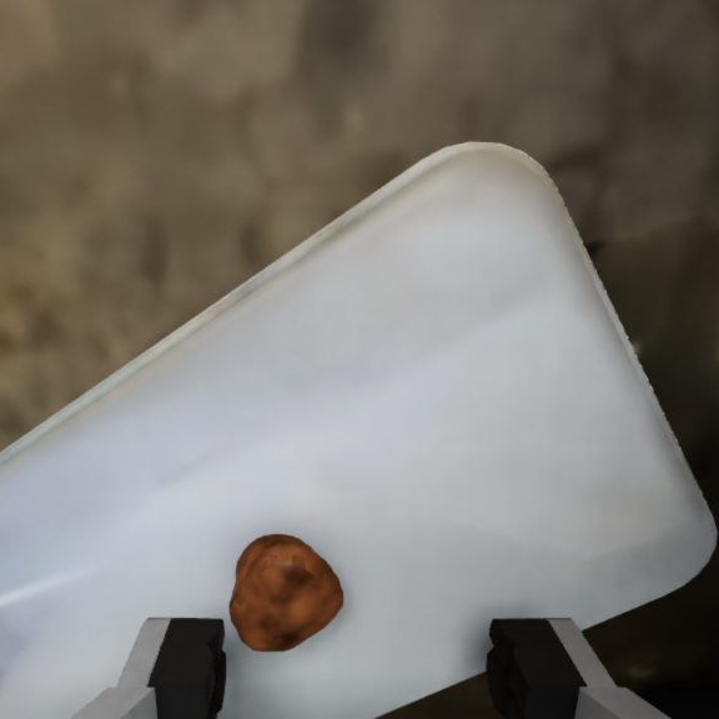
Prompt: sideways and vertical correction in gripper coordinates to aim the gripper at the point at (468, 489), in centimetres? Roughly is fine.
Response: right: 3 centimetres and up: 2 centimetres

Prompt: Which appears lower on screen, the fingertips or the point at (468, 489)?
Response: the fingertips

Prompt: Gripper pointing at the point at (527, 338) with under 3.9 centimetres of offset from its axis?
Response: nope

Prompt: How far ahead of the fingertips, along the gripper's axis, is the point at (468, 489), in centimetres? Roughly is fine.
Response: approx. 2 centimetres

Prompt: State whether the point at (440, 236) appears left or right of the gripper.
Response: right

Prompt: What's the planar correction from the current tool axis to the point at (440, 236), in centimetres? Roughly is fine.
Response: right: 1 centimetre and up: 8 centimetres

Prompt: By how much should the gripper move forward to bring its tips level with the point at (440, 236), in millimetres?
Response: approx. 12 millimetres

